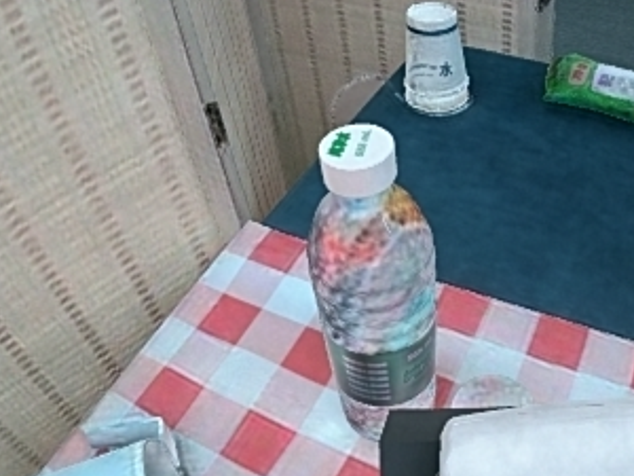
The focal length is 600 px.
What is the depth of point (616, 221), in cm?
48.8
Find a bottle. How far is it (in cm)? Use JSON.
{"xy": [377, 259], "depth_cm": 26.2}
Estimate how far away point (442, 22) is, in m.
0.585
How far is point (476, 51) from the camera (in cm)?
73.7
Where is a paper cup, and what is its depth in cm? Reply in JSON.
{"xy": [434, 20], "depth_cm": 59.7}
